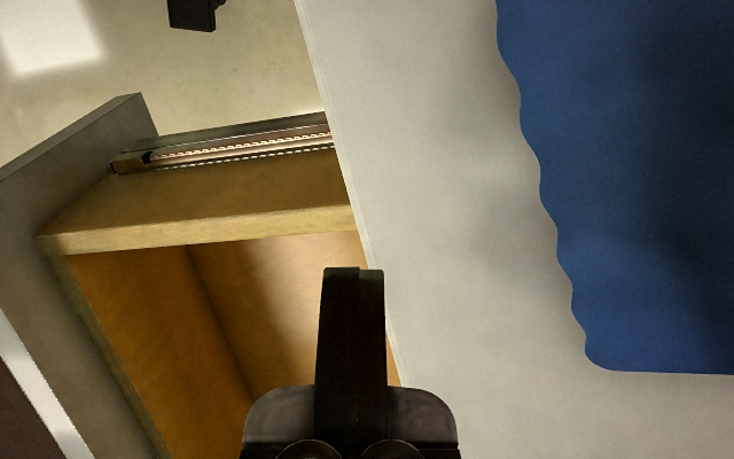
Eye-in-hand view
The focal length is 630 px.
Q: How much more remote from the camera is the spot at 224,91 than the spot at 411,31? Measure in meters. Round it.
A: roughly 0.99 meters
Q: Depth reading at the spot at 397,7? Measure in meters. Round it.
A: roughly 0.14 meters
Q: Which has the lower depth value, the spot at 543,297 or the spot at 284,425?
A: the spot at 284,425
Q: How much distance separates the camera from the spot at 619,189? Measure in meters. Round it.
A: roughly 0.12 meters
Q: The spot at 187,31 is how far from the camera? Measure in meters. Round it.
A: roughly 1.08 meters
